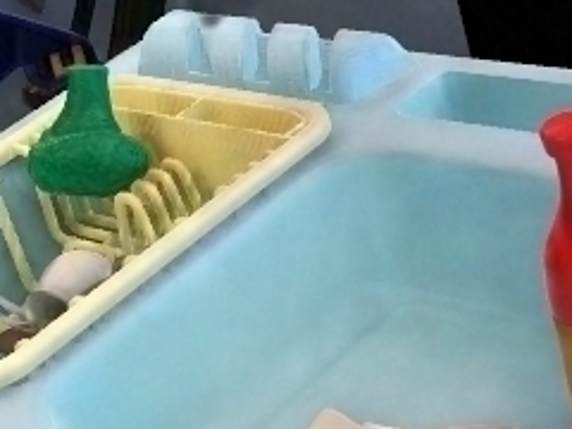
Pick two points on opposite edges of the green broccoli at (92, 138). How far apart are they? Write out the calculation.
Physical span ≈ 4.2 cm
Endpoints: (54, 120), (149, 165)
Apparent span = √((149 − 54)² + (165 − 120)²) = 105 px
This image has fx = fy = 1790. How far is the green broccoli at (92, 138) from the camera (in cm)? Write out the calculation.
Depth = focal length × physical span / apparent span = 1790 × 4.2 / 105 = 71.6 cm
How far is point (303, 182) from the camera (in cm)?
62.5
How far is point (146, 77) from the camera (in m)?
0.729
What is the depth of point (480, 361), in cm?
59.7
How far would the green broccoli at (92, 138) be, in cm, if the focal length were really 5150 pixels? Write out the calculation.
Depth = focal length × physical span / apparent span = 5150 × 4.2 / 105 = 206.0 cm
